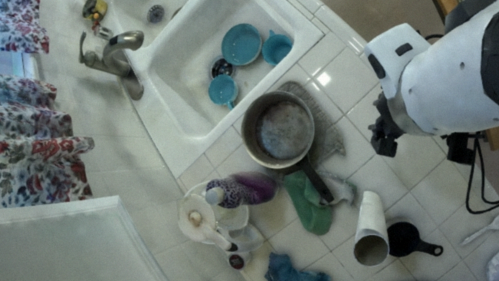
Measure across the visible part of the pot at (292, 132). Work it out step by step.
Real span ≈ 13.1 cm
Endpoints: (253, 159), (311, 144)
Span in pixels = sqrt((311 - 253)^2 + (159 - 144)^2) = 60 px
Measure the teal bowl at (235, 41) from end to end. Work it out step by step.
Real span ≈ 14.1 cm
Endpoints: (241, 23), (241, 65)
Span in pixels = 65 - 23 = 42 px
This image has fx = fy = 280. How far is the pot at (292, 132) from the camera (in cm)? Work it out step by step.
Distance = focal length * real span / span in pixels = 280 * 13.1 / 60 = 61.1 cm
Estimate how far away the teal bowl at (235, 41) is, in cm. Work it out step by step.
Distance = focal length * real span / span in pixels = 280 * 14.1 / 42 = 94.0 cm
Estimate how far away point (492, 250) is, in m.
0.44
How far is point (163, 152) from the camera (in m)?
0.78
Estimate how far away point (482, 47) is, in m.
0.14
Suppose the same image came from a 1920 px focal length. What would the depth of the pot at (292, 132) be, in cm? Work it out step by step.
Distance = focal length * real span / span in pixels = 1920 * 13.1 / 60 = 419.2 cm
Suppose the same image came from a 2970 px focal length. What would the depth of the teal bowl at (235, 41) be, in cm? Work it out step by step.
Distance = focal length * real span / span in pixels = 2970 * 14.1 / 42 = 997.1 cm
